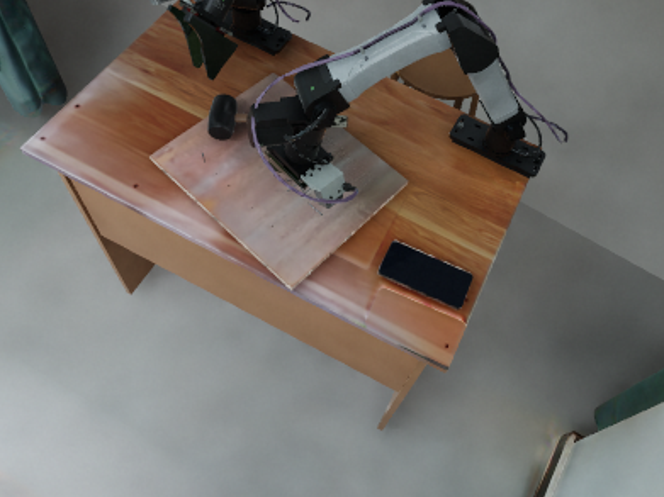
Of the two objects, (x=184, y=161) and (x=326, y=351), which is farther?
(x=326, y=351)

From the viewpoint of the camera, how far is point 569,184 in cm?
211.6

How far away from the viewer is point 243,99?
1.268m

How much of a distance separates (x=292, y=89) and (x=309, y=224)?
33.5cm

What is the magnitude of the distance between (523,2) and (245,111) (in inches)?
71.71

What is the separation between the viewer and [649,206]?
2094 millimetres

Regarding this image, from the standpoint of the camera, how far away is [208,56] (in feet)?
3.615

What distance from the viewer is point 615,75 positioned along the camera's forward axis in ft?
7.802

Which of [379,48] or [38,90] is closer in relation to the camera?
[379,48]

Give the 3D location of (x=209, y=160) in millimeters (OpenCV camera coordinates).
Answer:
(-231, -177, 1193)

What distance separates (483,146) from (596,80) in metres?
1.430

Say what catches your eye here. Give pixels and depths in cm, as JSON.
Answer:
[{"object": "black phone", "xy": [410, 265], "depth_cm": 111.2}]

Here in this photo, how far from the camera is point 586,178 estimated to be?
2.131 m

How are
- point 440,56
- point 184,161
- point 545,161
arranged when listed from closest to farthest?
point 184,161 < point 440,56 < point 545,161

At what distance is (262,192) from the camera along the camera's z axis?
1.167 m

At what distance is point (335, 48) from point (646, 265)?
4.548ft

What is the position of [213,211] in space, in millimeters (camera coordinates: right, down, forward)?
(-214, -75, 1142)

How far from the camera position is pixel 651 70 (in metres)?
2.405
